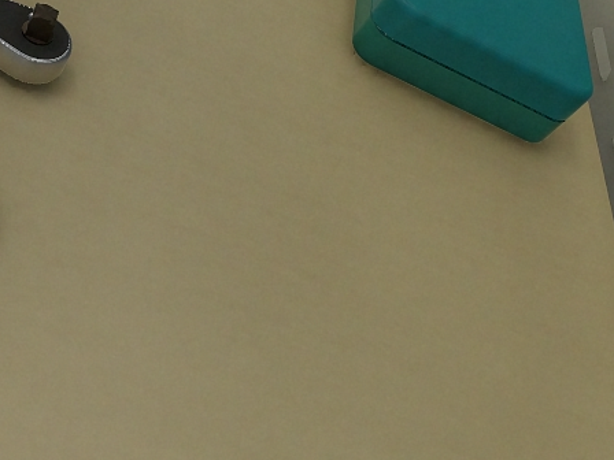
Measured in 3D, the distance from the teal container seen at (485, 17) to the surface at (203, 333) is 32.3 cm.
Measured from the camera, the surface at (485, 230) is 62.6 cm away.
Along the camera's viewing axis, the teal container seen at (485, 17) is 66.3 cm out.
